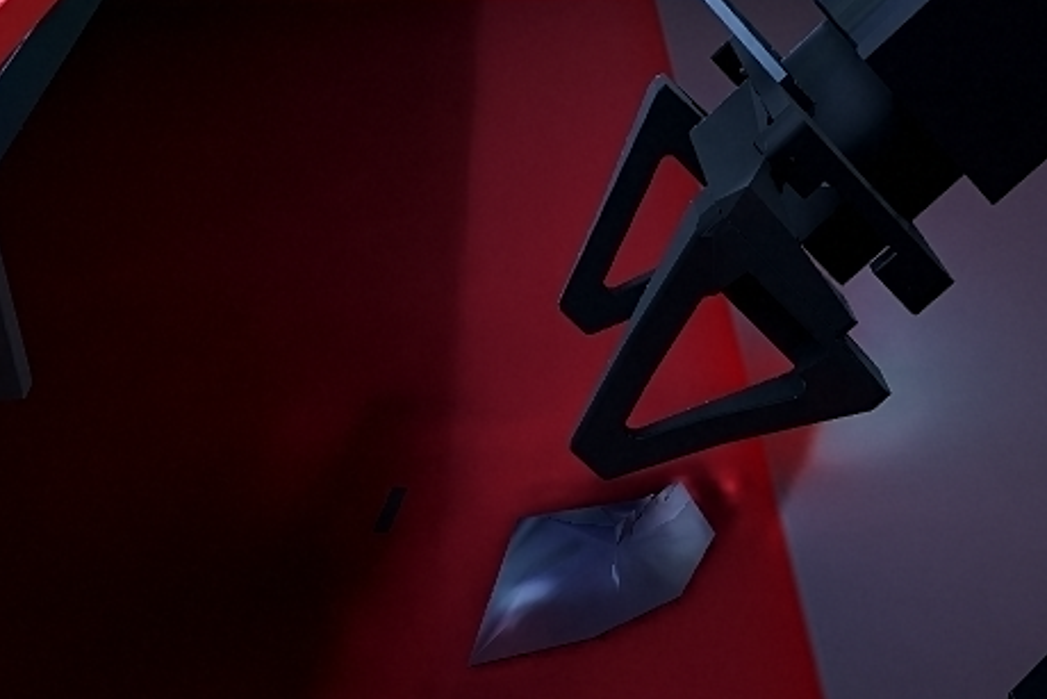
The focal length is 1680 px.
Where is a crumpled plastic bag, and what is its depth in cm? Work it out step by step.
Location: (595, 561)
Endpoints: (492, 593), (710, 543)
Size in pixels = sqrt((710 - 492)^2 + (593 - 543)^2) = 224 px
True size ≈ 22.9 cm
Distance from the camera = focal length * true size / size in pixels = 1680 * 22.9 / 224 = 171.8 cm
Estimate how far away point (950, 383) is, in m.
1.96
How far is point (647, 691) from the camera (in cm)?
151.0
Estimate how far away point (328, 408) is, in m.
1.90
